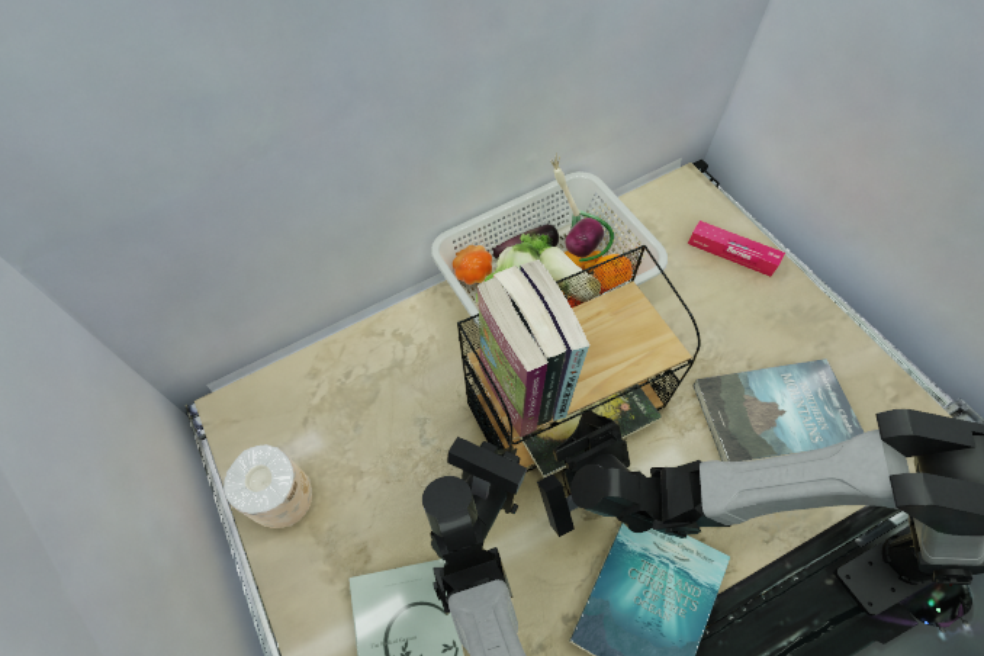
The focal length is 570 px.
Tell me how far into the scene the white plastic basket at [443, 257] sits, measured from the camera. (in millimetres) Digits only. 1041
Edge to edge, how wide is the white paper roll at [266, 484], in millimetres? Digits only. 139
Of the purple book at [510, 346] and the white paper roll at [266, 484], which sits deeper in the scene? white paper roll
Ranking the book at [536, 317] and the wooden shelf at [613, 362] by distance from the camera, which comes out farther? wooden shelf
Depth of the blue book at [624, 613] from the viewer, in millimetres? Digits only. 805
